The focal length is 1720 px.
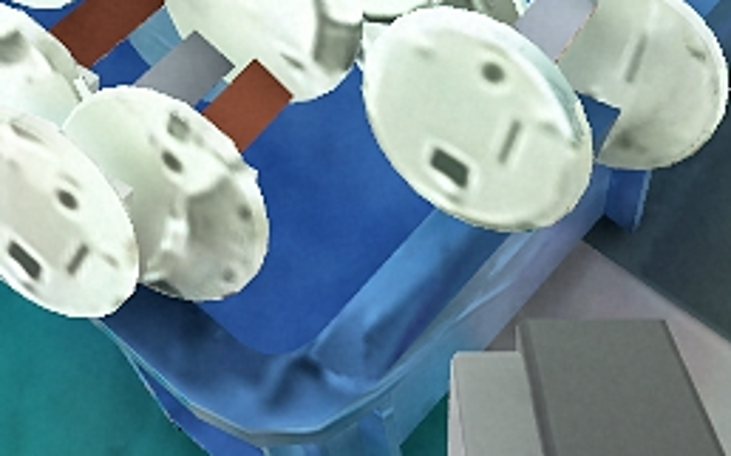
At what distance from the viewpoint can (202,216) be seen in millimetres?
290

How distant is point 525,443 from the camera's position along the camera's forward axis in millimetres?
69

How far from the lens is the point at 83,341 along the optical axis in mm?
441

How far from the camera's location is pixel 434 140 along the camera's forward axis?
0.29m

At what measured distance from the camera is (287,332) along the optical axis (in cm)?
43.4

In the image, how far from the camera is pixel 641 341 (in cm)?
7.5

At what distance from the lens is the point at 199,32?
32.0 cm

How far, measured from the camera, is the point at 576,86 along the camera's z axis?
1.074 feet

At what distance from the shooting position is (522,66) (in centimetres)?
26.6
